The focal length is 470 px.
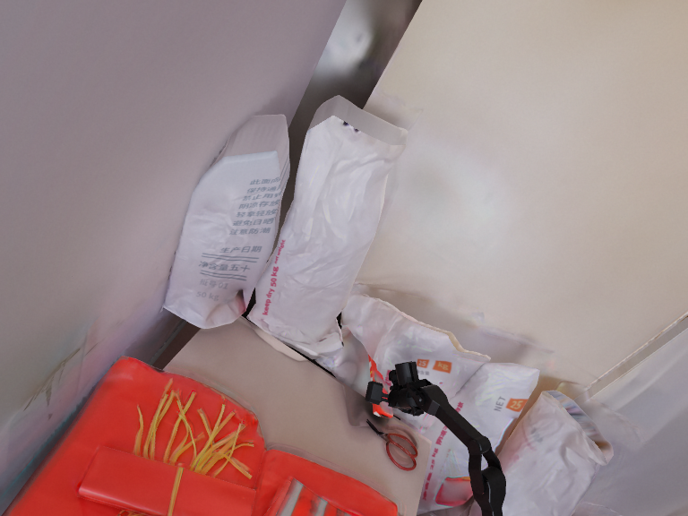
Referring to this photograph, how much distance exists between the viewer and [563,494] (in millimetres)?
1582

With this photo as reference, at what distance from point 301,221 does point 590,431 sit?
1.140 metres

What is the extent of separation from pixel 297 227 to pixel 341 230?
123 millimetres

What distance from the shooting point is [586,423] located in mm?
1495

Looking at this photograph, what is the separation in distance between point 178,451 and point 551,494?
4.094ft

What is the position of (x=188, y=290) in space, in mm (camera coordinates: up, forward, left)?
(-88, 1263, 419)

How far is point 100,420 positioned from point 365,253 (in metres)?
0.760

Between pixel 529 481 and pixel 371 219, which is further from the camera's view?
pixel 529 481

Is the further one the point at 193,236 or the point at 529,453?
the point at 529,453

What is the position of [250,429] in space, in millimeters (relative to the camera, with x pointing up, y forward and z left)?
(-447, 1221, 244)

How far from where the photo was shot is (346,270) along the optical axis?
1.310m

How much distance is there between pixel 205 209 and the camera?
41.57 inches

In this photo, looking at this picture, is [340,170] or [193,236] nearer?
[193,236]

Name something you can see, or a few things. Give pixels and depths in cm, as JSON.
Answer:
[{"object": "white sack", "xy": [335, 185], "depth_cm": 119.5}, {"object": "red-handled scissors", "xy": [391, 442], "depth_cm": 141.5}]

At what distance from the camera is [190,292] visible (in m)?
1.267

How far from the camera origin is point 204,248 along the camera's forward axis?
3.724 ft

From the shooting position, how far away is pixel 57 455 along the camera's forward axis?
98.5 centimetres

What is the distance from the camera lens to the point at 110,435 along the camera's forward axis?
1051mm
